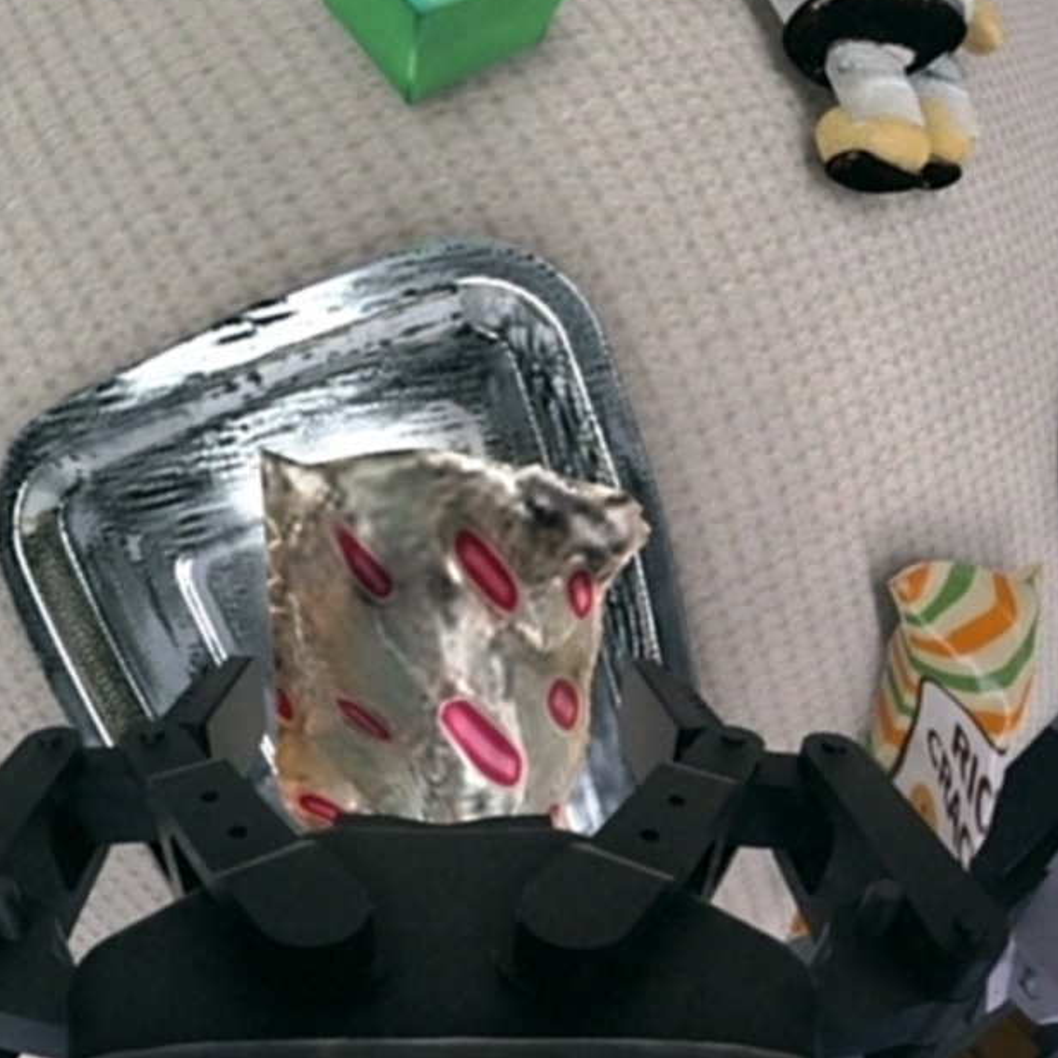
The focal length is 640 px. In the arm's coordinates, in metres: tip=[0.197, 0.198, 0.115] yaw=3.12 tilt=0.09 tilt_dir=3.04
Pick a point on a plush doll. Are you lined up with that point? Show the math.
Plush doll: pixel (904, 112)
Where the gripper would land: (430, 632)
Offset right in the picture ≈ 0.136 m
Offset up in the picture ≈ 0.168 m
Picture right, in the arm's axes = (cos(yaw), sin(yaw)) = (cos(3.12), sin(3.12)) = (-1.000, 0.022)
Picture up, in the arm's axes = (-sin(yaw), cos(yaw)) = (-0.022, -1.000)
Move = offset right * picture right + offset up * picture up = 0.136 * (-1.000, 0.022) + 0.168 * (-0.022, -1.000) = (-0.140, -0.165) m
Target = tip + move = (0.197, 0.198) + (-0.140, -0.165) = (0.057, 0.033) m
Distance to move = sqrt((-0.140)^2 + (-0.165)^2) = 0.216 m
Lined up (within 0.02 m)? 0.216 >= 0.02, so no
